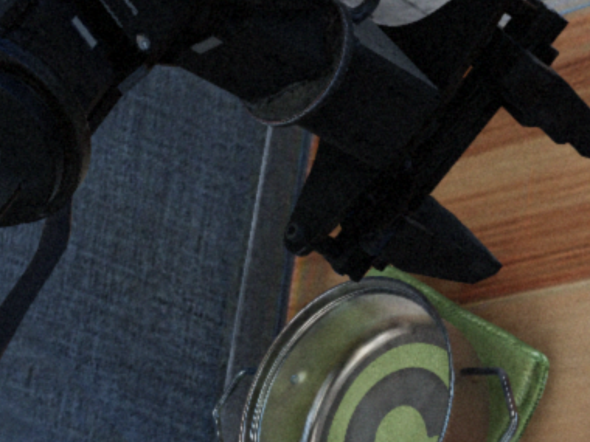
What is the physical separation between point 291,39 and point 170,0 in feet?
0.158

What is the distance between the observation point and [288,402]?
0.706m

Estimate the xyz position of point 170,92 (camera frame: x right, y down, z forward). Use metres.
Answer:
(-0.055, -0.057, 0.830)

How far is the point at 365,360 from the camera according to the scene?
2.321 ft

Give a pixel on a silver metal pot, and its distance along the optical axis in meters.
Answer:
(275, 411), 0.702 meters

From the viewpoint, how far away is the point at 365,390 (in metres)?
0.702

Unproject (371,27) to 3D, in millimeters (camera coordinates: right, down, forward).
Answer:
(23, -57, 556)

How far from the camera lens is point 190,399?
80.4 centimetres

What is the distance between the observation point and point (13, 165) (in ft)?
1.318

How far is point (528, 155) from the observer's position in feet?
2.295

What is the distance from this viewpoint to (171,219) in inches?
32.14

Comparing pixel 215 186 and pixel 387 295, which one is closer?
pixel 387 295

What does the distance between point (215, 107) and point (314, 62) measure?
0.349 metres

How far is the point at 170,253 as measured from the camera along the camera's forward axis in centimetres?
81.2

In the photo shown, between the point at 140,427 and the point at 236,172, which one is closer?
the point at 140,427

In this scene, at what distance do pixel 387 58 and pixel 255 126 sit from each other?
34.3 cm

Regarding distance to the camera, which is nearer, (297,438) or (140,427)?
(297,438)

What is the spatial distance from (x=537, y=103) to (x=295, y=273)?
0.762 feet
